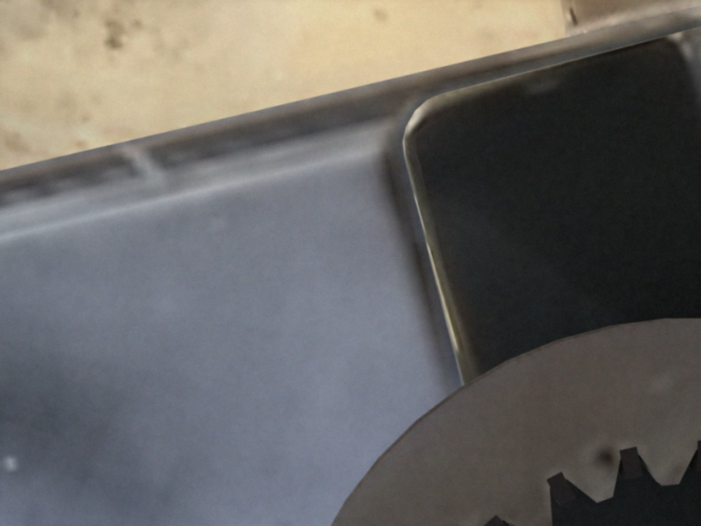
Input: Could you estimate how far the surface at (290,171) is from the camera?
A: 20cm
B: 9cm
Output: A
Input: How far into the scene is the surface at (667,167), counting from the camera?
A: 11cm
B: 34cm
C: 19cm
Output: C
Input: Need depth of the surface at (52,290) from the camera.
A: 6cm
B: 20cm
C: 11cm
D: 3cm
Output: B
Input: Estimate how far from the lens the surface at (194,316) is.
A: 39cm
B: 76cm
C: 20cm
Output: C
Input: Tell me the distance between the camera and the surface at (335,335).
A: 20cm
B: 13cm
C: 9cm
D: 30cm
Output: A
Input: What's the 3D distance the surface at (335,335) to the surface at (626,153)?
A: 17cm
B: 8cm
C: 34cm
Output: B
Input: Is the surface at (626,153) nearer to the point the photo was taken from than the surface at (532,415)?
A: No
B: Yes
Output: A
